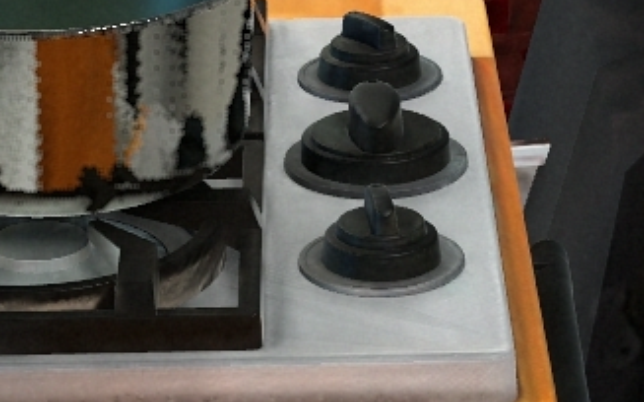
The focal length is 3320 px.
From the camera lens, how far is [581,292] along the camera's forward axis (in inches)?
67.96

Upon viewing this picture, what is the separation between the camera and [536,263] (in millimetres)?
1186

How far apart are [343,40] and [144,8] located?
0.330 ft

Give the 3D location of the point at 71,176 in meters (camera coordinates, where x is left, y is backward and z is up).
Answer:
(0.073, -0.972, 0.007)

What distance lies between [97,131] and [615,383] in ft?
2.46

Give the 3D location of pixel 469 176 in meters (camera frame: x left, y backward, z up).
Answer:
(-0.048, -1.069, 0.008)

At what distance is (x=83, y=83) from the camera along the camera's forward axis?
0.96 meters

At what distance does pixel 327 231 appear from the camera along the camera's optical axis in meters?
1.00

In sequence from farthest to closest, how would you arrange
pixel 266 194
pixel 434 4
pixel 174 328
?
pixel 434 4 → pixel 266 194 → pixel 174 328

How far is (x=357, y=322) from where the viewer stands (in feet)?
3.18

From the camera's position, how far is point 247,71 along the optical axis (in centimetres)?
101.0

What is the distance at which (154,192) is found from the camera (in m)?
0.99

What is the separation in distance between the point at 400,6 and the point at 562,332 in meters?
0.19

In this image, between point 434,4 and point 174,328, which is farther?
point 434,4

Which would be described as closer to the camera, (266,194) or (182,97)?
(182,97)

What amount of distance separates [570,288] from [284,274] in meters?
0.20

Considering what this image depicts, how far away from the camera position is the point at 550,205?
6.111 ft

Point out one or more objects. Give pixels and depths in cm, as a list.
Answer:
- stove knob (379,48): 113.9 cm
- steel pot (16,69): 95.6 cm
